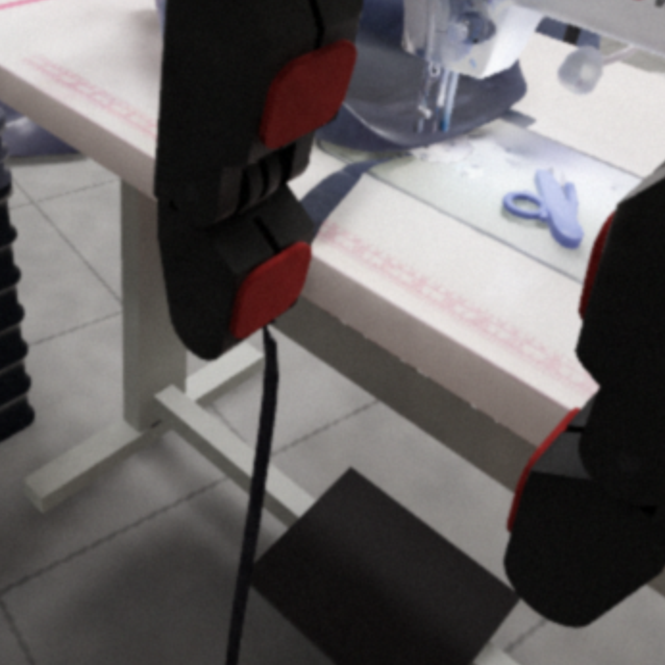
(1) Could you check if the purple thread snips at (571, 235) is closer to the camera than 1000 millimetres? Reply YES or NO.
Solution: YES.
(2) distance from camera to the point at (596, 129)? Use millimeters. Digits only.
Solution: 806
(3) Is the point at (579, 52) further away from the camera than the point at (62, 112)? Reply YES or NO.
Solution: NO.
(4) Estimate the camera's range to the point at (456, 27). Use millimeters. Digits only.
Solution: 610
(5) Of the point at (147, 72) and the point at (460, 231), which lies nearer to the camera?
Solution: point at (460, 231)
